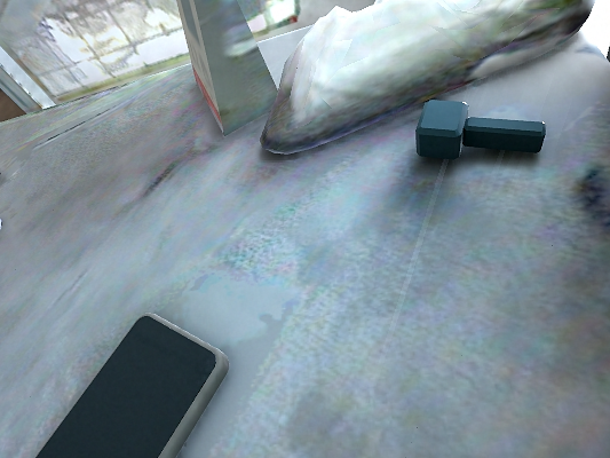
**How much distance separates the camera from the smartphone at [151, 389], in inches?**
9.5

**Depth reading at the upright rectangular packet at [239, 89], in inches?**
14.0

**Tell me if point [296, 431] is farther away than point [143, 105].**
nope

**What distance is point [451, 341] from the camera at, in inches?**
8.5

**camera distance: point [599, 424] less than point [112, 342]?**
yep

